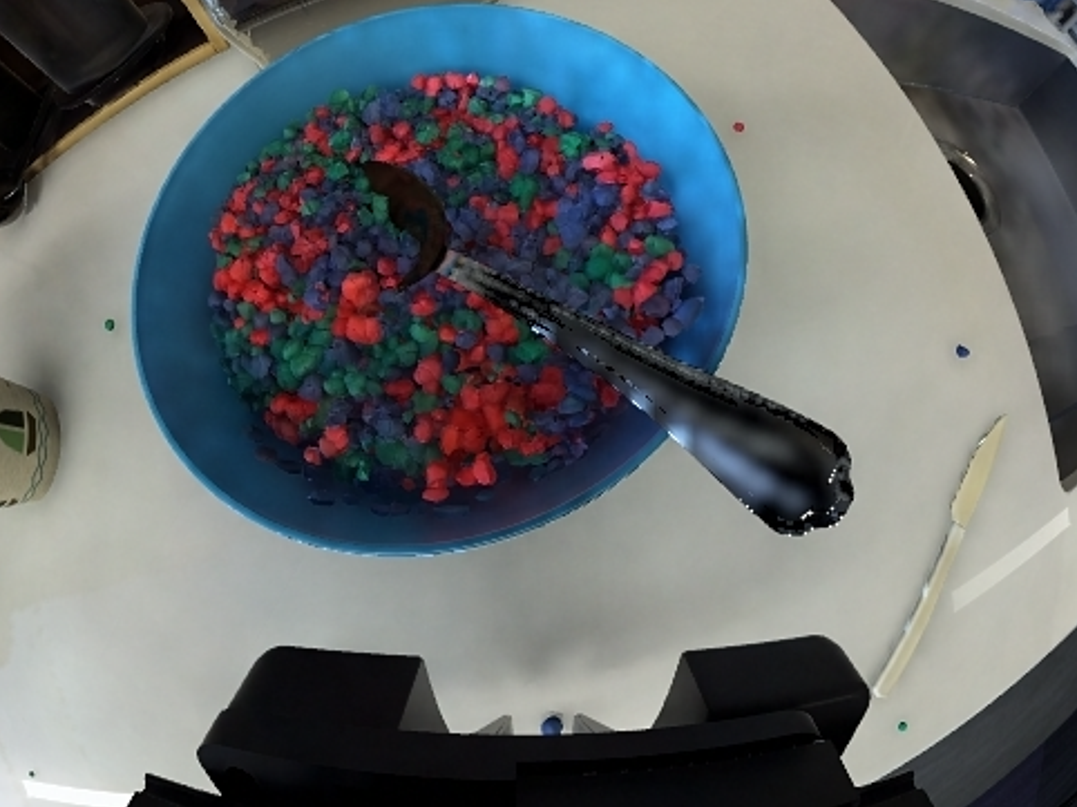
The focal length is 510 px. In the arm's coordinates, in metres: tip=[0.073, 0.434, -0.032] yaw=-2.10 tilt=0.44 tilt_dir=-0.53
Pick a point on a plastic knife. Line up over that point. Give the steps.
Plastic knife: at (990, 443)
Where the gripper would land: (541, 700)
Offset right in the image ≈ 0.213 m
Offset up in the image ≈ 0.089 m
Image right, in the arm's axes = (cos(yaw), sin(yaw)) = (cos(-2.10), sin(-2.10)) = (-0.505, -0.863)
Image up, in the arm's axes = (-sin(yaw), cos(yaw)) = (0.863, -0.505)
Move = offset right × image right + offset up × image up = 0.213 × (-0.505, -0.863) + 0.089 × (0.863, -0.505) = (-0.031, -0.229) m
Target = tip + move = (0.073, 0.434) + (-0.031, -0.229) = (0.042, 0.205) m
Length of the move = √((-0.031)² + (-0.229)²) = 0.231 m
Lined up before the move (within 0.02 m)? 0.231 ≥ 0.02, so no
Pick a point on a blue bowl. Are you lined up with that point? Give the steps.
Blue bowl: at (168, 340)
Where the gripper would land: (541, 700)
Offset right in the image ≈ -0.110 m
Offset up in the image ≈ 0.120 m
Image right, in the arm's axes = (cos(yaw), sin(yaw)) = (cos(-2.10), sin(-2.10)) = (-0.505, -0.863)
Image up, in the arm's axes = (-sin(yaw), cos(yaw)) = (0.863, -0.505)
Move = offset right × image right + offset up × image up = -0.110 × (-0.505, -0.863) + 0.120 × (0.863, -0.505) = (0.159, 0.034) m
Target = tip + move = (0.073, 0.434) + (0.159, 0.034) = (0.232, 0.468) m
Length of the move = √(0.159² + 0.034²) = 0.163 m
Lined up (within 0.02 m)? 0.163 ≥ 0.02, so no
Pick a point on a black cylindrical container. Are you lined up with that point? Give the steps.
Black cylindrical container: at (117, 54)
Where the gripper would land: (541, 700)
Offset right in the image ≈ -0.231 m
Offset up in the image ≈ 0.317 m
Image right, in the arm's axes = (cos(yaw), sin(yaw)) = (cos(-2.10), sin(-2.10)) = (-0.505, -0.863)
Image up, in the arm's axes = (-sin(yaw), cos(yaw)) = (0.863, -0.505)
Move = offset right × image right + offset up × image up = -0.231 × (-0.505, -0.863) + 0.317 × (0.863, -0.505) = (0.390, 0.039) m
Target = tip + move = (0.073, 0.434) + (0.390, 0.039) = (0.463, 0.473) m
Length of the move = √(0.390² + 0.039²) = 0.392 m
Lined up (within 0.02 m)? 0.392 ≥ 0.02, so no
